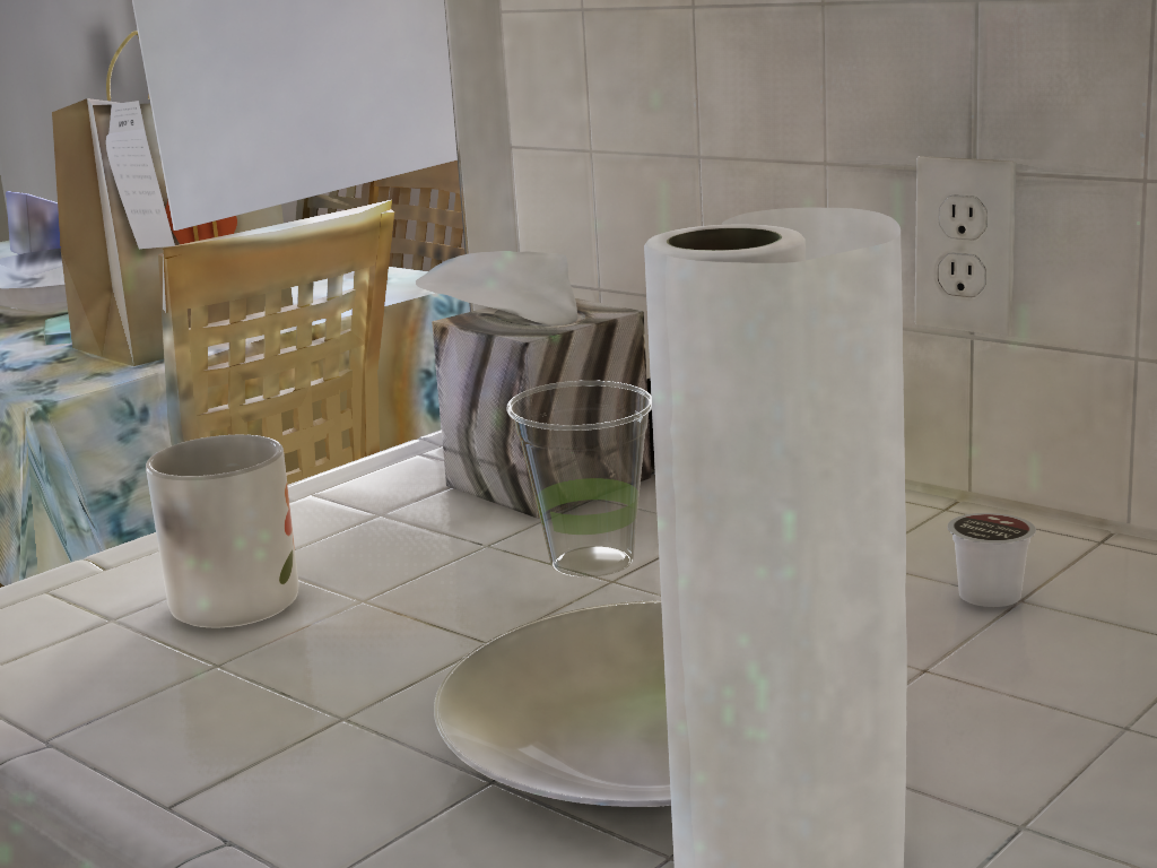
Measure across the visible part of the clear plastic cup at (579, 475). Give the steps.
True size: about 13.1 cm
Endpoints: (579, 381), (579, 576)
Size in pixels = 576 - 381 = 195 px
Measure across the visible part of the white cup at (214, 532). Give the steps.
True size: about 8.1 cm
Endpoints: (157, 539), (291, 523)
Size in pixels = sqrt((291 - 157)^2 + (539 - 523)^2) = 135 px
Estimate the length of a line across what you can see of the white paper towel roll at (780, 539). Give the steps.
True size: about 9.6 cm
Endpoints: (658, 542), (906, 536)
Size in pixels = sqrt((906 - 658)^2 + (542 - 536)^2) = 248 px
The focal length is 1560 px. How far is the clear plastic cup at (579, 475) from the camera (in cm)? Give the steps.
Distance = focal length * true size / size in pixels = 1560 * 13.1 / 195 = 104.8 cm
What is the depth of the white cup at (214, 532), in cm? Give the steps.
Distance = focal length * true size / size in pixels = 1560 * 8.1 / 135 = 93.6 cm
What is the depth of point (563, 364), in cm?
109.5
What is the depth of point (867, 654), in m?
0.602
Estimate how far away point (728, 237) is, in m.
0.599
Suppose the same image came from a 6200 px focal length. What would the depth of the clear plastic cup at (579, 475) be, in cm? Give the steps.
Distance = focal length * true size / size in pixels = 6200 * 13.1 / 195 = 416.5 cm
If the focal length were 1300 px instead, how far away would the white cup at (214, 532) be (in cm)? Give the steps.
Distance = focal length * true size / size in pixels = 1300 * 8.1 / 135 = 78.0 cm
